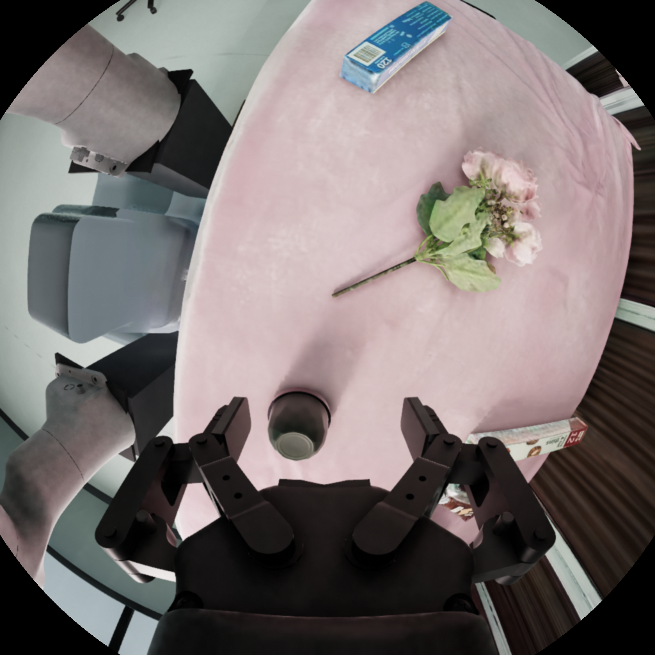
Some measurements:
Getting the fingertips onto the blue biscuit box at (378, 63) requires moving 59 mm right, 324 mm up and 132 mm forward.
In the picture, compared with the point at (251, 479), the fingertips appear higher.
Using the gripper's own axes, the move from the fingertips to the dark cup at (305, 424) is 23 mm left, 92 mm down and 113 mm forward.
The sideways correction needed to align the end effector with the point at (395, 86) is 88 mm right.
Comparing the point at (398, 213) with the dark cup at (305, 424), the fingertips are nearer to the dark cup at (305, 424).
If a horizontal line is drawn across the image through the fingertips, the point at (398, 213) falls above it.
